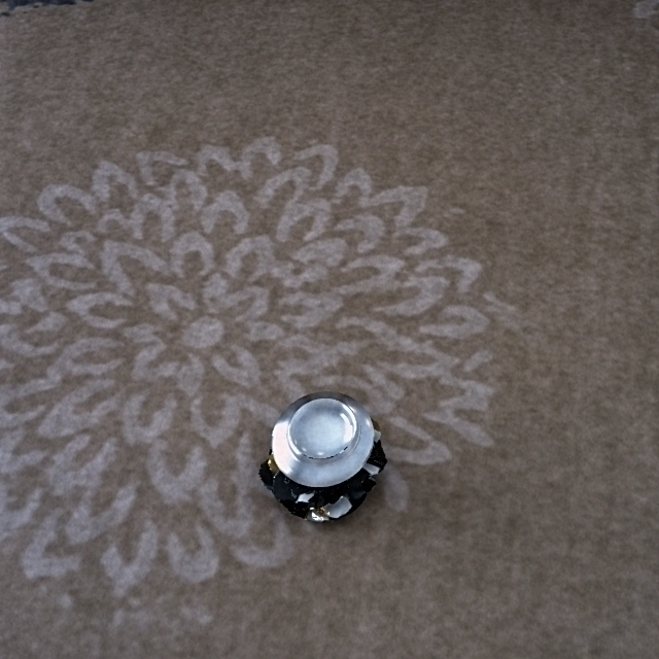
Q: Do you think pixel (101, 45) or pixel (428, 491) is closer to the camera?
A: Going with pixel (428, 491).
Q: What's the depth to the small crumpled container @ (342, 452)? I need it in cm.
A: Around 81.4 cm.
Q: depth of pixel (185, 497)
I need it in cm.
A: It's roughly 85.8 cm from the lens.
Q: Estimate how far from the lens pixel (299, 118) is. I need it in cm.
A: About 112.5 cm.
Q: What's the spatial distance between pixel (552, 403) and pixel (327, 242)? I need it in cm.
A: Straight line: 21.8 cm.
Q: Give me the depth of pixel (552, 403). I need it in cm.
A: Around 90.7 cm.
Q: How far does the camera sit from pixel (136, 142)? I need it in cm.
A: I'd estimate 110.7 cm.
Q: How far from the camera would you say pixel (327, 242) is? I need it in cm.
A: Its depth is about 102.0 cm.
